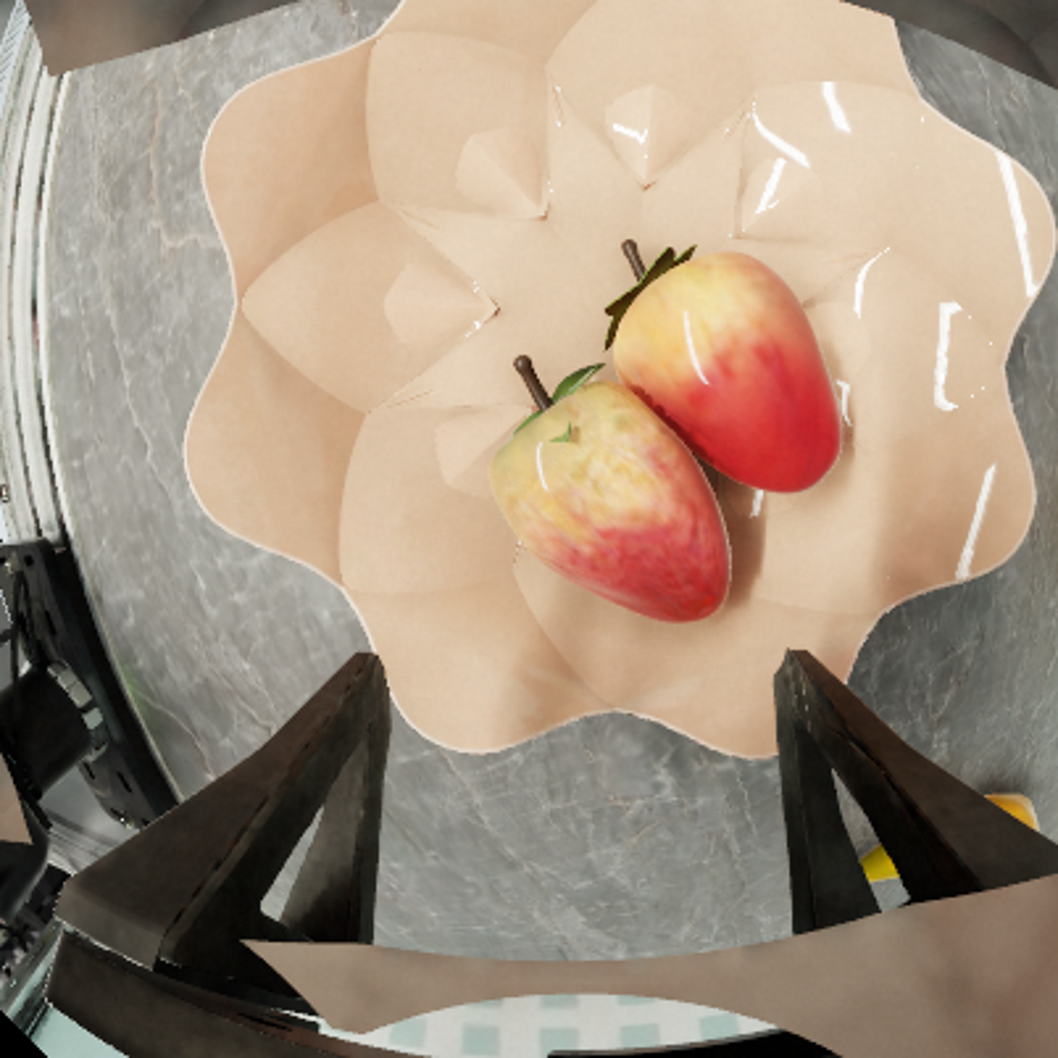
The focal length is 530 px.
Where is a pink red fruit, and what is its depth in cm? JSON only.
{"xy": [567, 467], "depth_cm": 12.0}
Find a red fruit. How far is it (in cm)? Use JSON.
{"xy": [711, 375], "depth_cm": 12.2}
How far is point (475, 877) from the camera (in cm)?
24.1
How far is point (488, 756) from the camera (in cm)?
21.7
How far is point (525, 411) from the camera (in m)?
0.167
